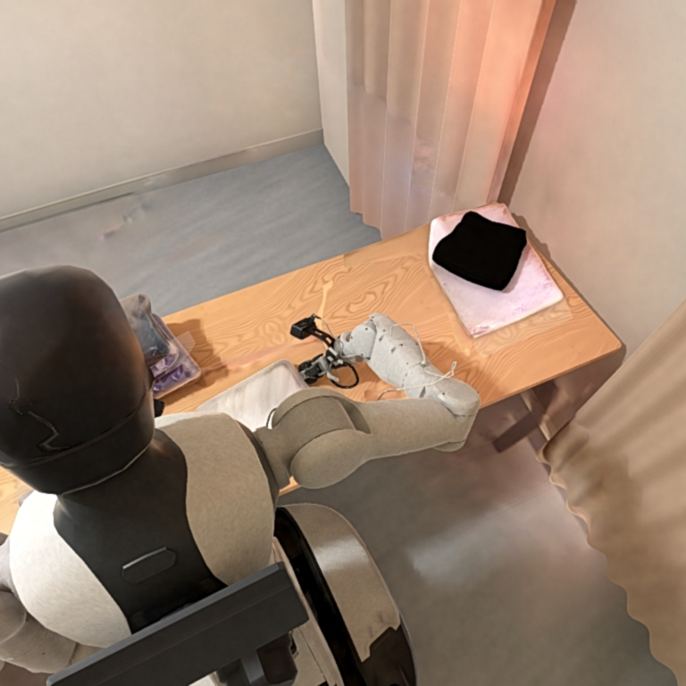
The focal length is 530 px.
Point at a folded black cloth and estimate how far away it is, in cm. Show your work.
Pixel: (478, 237)
Edge pixels: (446, 235), (517, 264)
Apparent span = √((517 - 446)² + (264 - 235)²) = 77 px
Physical span ≈ 21.6 cm
Distance = focal length × physical span / apparent span = 530 × 21.6 / 77 = 148.7 cm
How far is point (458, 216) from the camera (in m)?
1.605
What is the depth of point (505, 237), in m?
1.520
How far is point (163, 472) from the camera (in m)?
0.592
